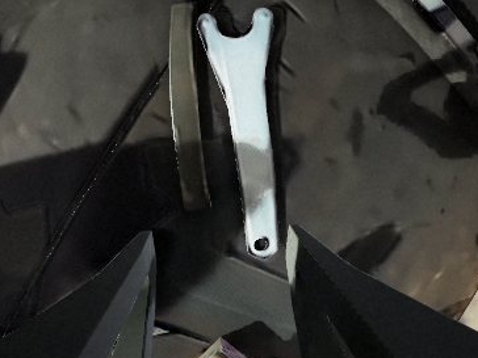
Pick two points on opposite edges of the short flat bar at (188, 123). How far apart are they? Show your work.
Actual size ≈ 11.5 cm
Endpoints: (180, 4), (194, 209)
Size in pixels = √((194 - 180)² + (209 - 4)²) = 205 px
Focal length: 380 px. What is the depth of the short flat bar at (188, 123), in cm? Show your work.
Depth = focal length × actual size / size in pixels = 380 × 11.5 / 205 = 21.3 cm
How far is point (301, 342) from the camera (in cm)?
9.8
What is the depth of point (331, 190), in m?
0.21
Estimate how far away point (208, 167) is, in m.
0.21
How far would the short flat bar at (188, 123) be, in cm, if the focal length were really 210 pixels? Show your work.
Depth = focal length × actual size / size in pixels = 210 × 11.5 / 205 = 11.8 cm
